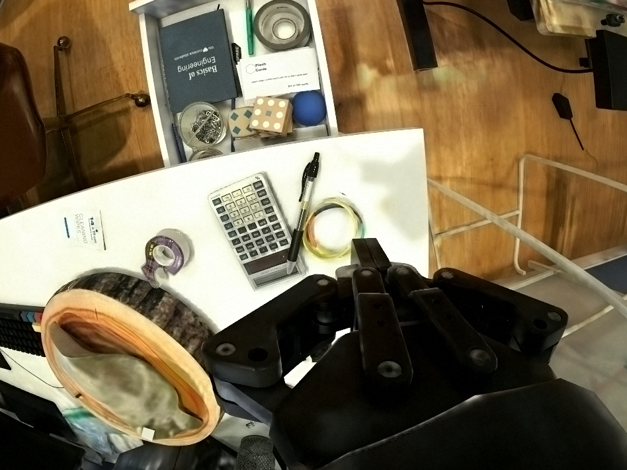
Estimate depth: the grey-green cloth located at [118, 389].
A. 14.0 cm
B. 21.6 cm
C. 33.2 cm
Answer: C
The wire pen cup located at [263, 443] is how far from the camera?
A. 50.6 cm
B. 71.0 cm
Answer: A
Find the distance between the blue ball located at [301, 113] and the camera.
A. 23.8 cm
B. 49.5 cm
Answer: B
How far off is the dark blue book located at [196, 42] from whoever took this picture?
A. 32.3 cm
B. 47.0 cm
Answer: B
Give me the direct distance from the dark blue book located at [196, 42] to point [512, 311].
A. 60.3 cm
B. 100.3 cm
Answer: A
